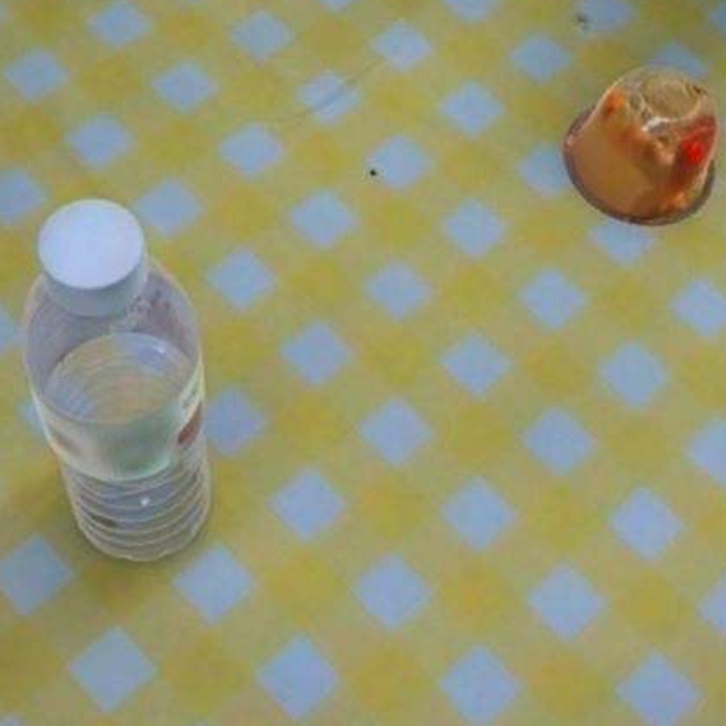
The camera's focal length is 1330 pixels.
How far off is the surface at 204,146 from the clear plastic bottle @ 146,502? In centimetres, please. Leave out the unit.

23.8

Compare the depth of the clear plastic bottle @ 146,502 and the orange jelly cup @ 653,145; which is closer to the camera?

clear plastic bottle

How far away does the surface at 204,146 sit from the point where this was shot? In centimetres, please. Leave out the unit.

68.8

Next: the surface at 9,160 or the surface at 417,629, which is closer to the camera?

surface at 417,629

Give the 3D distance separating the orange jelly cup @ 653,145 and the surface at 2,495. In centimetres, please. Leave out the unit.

35.5

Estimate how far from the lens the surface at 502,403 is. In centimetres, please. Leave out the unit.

63.8

